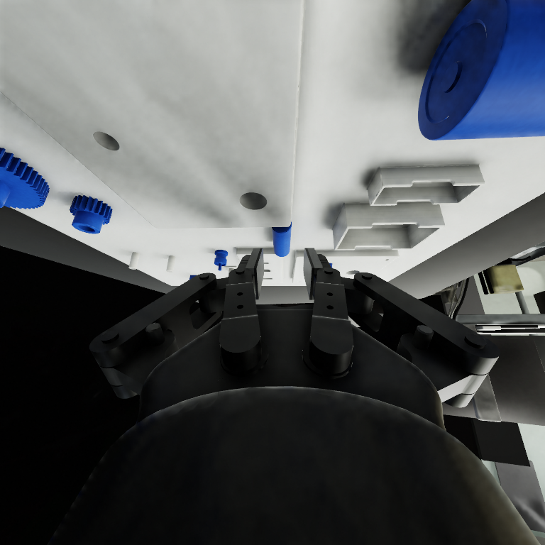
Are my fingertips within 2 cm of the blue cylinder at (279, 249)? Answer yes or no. no
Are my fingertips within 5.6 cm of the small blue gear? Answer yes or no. no
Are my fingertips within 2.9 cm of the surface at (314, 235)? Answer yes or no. no
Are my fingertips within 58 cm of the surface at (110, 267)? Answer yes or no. yes
